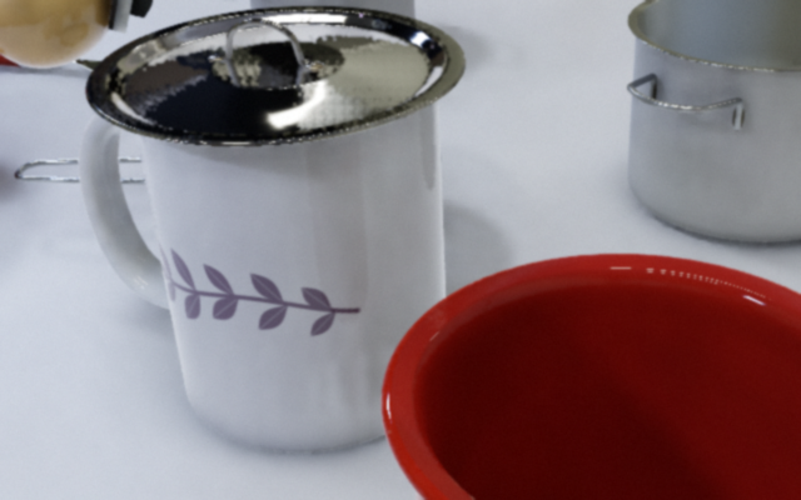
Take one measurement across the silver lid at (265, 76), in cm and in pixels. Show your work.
True size ≈ 9.8 cm
Edges: (85, 92), (465, 60)
Size in the image = √((465 − 85)² + (92 − 60)²) = 381 px
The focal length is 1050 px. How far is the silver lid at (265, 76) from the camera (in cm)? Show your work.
Distance = focal length × true size ÷ size in the image = 1050 × 9.8 ÷ 381 = 27.0 cm
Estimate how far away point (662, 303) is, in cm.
22.0
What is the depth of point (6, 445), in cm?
30.5
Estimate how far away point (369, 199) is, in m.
0.262
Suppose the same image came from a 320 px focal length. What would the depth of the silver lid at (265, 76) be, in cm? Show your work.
Distance = focal length × true size ÷ size in the image = 320 × 9.8 ÷ 381 = 8.2 cm
